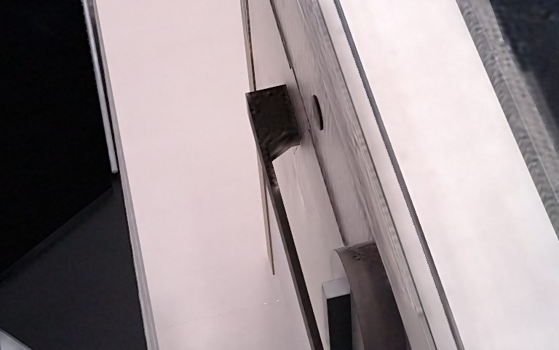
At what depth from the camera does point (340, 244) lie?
0.419 m

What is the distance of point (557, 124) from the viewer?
0.295 metres

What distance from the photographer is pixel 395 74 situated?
1.019 feet

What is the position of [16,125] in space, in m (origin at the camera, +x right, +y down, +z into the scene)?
(-0.058, -0.011, 0.235)

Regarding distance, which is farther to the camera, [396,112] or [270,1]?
[270,1]

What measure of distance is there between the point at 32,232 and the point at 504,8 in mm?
164

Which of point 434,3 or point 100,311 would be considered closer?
point 100,311

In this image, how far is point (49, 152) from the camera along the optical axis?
23.1 cm

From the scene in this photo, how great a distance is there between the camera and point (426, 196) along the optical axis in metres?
0.289

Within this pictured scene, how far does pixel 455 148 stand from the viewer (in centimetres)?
29.7

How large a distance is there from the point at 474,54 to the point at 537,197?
51mm

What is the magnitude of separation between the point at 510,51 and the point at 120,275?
0.478ft

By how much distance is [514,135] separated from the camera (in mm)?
297

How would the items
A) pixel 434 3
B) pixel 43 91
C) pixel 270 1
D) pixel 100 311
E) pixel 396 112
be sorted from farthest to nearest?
pixel 270 1, pixel 434 3, pixel 396 112, pixel 43 91, pixel 100 311

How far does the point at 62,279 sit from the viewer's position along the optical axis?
21.8 cm

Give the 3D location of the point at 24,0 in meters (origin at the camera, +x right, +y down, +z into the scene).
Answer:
(-0.061, -0.042, 0.254)

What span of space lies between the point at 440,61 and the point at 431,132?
25mm

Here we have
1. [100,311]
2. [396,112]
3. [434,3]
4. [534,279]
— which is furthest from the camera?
[434,3]

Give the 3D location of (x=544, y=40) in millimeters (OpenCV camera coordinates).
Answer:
(77, -39, 310)

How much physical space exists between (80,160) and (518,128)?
12.8 cm

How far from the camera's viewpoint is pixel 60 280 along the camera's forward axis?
218 mm

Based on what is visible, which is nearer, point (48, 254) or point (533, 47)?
point (48, 254)

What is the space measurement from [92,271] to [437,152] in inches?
4.57
